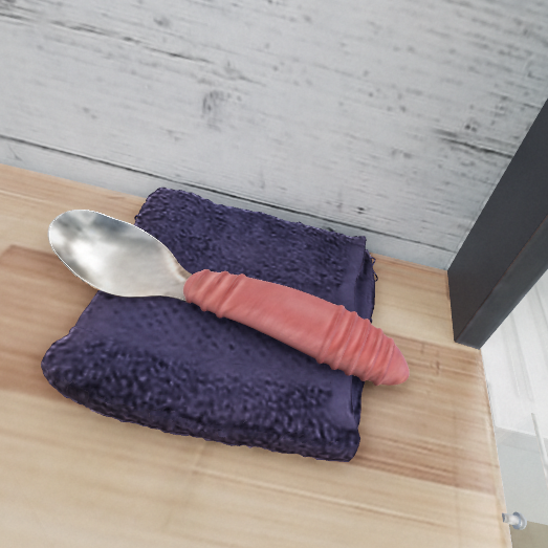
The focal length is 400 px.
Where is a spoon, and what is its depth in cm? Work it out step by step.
Location: (350, 348)
Opposite edges: (48, 231), (408, 370)
Size in the image = √((408 - 48)² + (370 - 231)²) = 386 px
Actual size ≈ 13.6 cm
Depth = focal length × actual size / size in the image = 400 × 13.6 / 386 = 14.1 cm
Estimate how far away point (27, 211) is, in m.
0.177
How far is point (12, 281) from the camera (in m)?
0.152
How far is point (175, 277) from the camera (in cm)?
15.1
